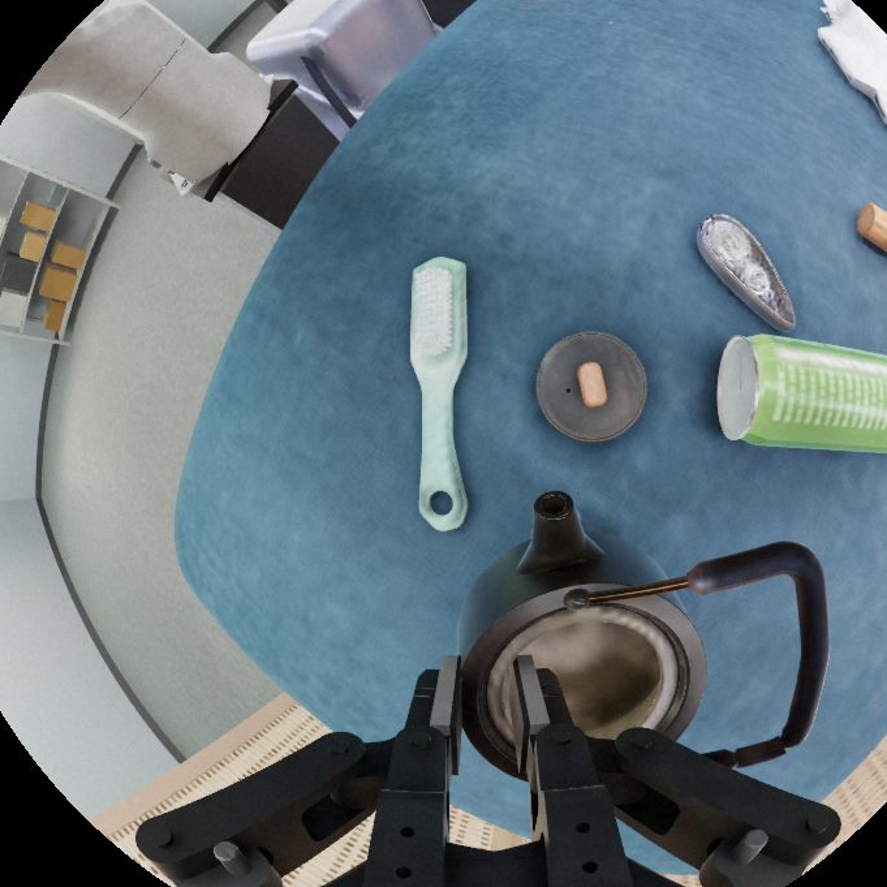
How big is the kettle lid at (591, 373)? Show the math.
Real size ≈ 5.8 cm
Edges: (591, 331), (591, 442)
Size in pixels = 442 - 331 = 111 px
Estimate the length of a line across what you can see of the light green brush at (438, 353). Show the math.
Real size ≈ 16.5 cm
Edges: (438, 258), (438, 529)
Size in pixels = 529 - 258 = 271 px
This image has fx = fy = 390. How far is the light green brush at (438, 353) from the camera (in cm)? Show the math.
Distance from the camera = focal length × real size / size in pixels = 390 × 16.5 / 271 = 23.7 cm
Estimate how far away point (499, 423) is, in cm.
21.7
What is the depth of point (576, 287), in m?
0.209
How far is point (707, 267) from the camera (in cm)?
18.8
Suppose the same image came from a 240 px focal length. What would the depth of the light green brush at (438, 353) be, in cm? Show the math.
Distance from the camera = focal length × real size / size in pixels = 240 × 16.5 / 271 = 14.6 cm
